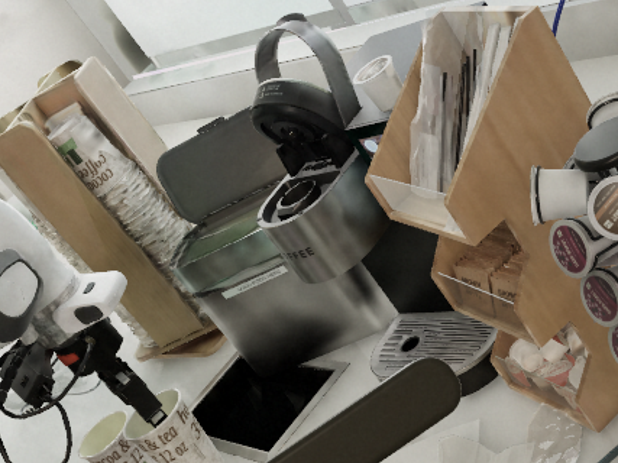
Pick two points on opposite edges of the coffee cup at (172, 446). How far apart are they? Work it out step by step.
True size ≈ 7.0 cm
Edge pixels: (156, 461), (199, 424)
Size in pixels = √((199 − 156)² + (461 − 424)²) = 57 px
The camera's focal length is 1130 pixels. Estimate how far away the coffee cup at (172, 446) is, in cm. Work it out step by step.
Distance from the camera = focal length × true size ÷ size in pixels = 1130 × 7.0 ÷ 57 = 138.8 cm
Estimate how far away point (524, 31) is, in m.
1.019
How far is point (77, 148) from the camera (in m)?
1.684
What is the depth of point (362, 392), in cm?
150.2
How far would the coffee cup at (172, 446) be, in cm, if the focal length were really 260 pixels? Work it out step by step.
Distance from the camera = focal length × true size ÷ size in pixels = 260 × 7.0 ÷ 57 = 31.9 cm
